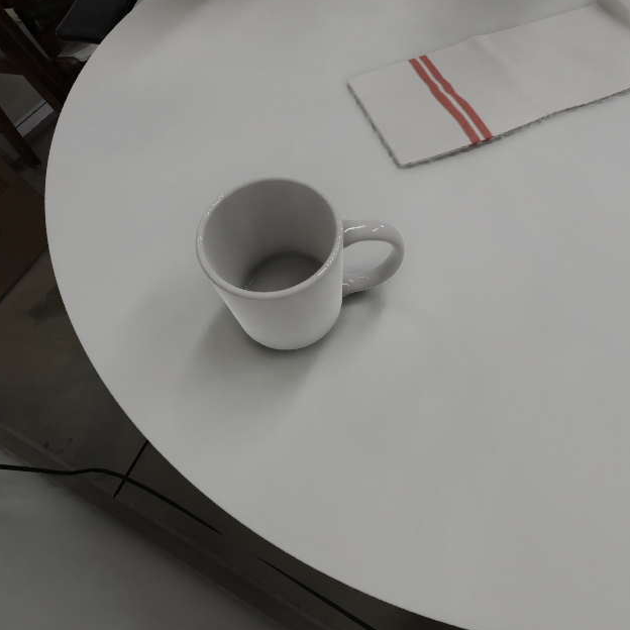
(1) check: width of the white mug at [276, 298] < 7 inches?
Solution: Yep
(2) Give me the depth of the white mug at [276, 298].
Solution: 7.3 inches
